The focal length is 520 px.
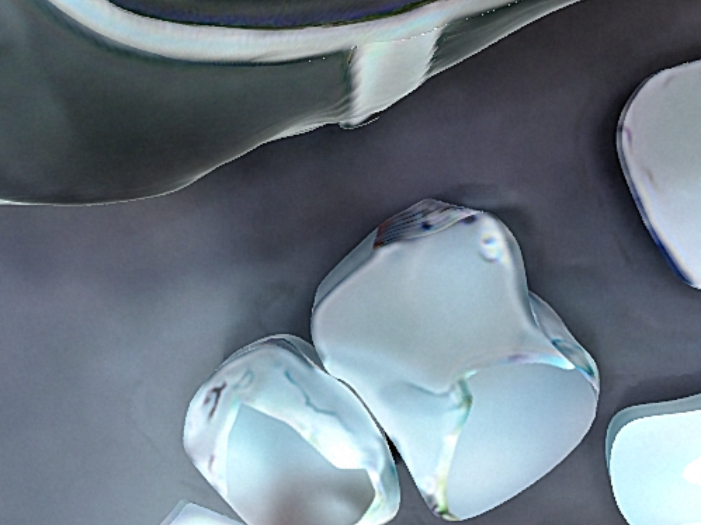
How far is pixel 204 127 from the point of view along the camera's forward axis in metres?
0.106

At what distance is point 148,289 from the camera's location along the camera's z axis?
0.551 feet

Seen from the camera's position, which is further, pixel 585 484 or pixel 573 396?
pixel 585 484

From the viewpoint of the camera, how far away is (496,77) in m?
0.154

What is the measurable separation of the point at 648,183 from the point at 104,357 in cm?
17.3

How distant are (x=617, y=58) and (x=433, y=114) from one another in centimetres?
4.5

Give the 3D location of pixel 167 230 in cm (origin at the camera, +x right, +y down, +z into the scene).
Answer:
(-6.1, -0.9, 16.4)

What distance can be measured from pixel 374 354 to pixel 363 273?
24 mm

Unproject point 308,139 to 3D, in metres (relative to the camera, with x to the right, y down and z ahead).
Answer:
(-0.014, -0.034, 0.158)

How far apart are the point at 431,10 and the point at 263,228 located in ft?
0.276

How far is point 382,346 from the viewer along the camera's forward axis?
15.2 centimetres

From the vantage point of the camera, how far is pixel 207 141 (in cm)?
11.0

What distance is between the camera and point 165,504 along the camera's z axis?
18.4 cm

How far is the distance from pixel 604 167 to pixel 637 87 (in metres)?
0.020

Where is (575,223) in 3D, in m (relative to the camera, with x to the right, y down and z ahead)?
(0.060, -0.009, 0.161)

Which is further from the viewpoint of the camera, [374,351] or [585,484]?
[585,484]

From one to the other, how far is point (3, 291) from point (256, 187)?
0.101m

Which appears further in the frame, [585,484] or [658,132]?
[585,484]

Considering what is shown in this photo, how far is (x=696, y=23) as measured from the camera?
15.1cm

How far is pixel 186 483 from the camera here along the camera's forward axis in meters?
0.182

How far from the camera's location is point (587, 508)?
0.581ft
